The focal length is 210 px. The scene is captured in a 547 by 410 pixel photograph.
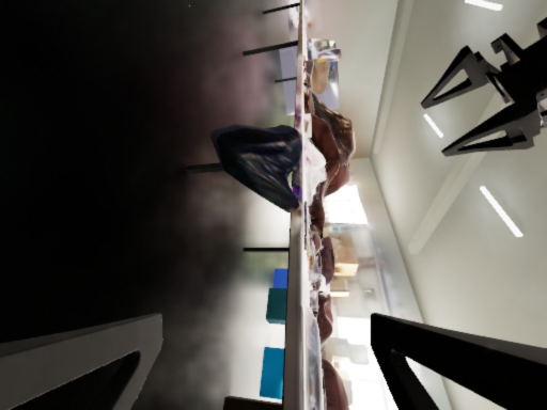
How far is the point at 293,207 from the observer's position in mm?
685

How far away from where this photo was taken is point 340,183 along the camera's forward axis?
1.483 meters

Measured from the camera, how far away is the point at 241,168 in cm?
73.6

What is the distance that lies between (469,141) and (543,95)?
0.065m

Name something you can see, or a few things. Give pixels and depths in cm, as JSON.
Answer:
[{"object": "black bag", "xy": [256, 147], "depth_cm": 83.4}]

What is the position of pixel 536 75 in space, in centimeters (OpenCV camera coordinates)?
(26.6, -13.1, 21.1)

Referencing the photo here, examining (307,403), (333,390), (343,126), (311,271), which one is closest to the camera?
(307,403)

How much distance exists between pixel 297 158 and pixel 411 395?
801mm

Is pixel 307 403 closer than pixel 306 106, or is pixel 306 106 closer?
pixel 307 403

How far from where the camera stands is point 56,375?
0.047 m

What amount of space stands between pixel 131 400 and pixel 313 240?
3.167 feet

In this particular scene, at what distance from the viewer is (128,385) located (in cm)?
6.8

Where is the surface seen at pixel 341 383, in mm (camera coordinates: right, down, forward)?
(414, 1091, 1277)

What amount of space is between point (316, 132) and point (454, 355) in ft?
4.558

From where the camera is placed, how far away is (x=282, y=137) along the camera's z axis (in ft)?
2.912

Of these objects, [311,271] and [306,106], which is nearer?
[311,271]

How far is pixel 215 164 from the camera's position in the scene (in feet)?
4.303

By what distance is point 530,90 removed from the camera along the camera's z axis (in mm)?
214
